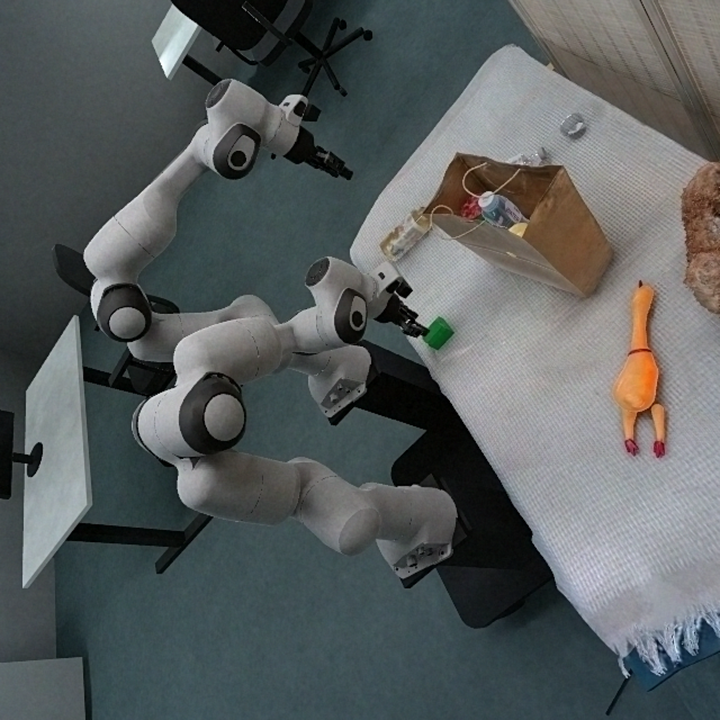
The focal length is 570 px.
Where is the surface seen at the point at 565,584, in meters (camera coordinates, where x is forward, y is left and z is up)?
(1.065, -0.385, -0.421)

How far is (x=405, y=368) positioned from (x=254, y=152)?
798mm

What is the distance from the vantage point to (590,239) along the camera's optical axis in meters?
1.12

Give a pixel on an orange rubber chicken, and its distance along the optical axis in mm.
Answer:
(635,396), 1008 mm

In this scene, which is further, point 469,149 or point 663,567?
point 469,149

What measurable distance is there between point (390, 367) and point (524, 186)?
664 mm

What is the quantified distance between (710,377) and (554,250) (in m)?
0.35

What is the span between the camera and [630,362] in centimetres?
105.1

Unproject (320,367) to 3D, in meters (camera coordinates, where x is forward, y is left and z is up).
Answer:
(1.475, 0.104, -0.019)

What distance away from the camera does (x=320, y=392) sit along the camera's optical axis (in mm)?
1560

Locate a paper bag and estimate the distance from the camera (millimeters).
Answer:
[572, 261], 1117 millimeters

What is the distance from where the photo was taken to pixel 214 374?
846 millimetres

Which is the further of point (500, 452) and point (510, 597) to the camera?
point (510, 597)

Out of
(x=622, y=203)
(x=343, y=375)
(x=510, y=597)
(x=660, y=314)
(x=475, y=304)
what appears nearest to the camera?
(x=660, y=314)

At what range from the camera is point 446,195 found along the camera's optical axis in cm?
121.9

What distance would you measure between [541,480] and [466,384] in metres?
0.29

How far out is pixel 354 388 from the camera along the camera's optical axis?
1.57 m

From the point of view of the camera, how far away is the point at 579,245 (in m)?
1.11

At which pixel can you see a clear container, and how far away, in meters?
[576, 132], 1.299 meters

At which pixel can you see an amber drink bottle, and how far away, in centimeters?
[403,243], 158.4 centimeters

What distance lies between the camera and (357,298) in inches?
44.47

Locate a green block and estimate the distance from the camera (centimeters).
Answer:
(441, 335), 140.4 centimeters
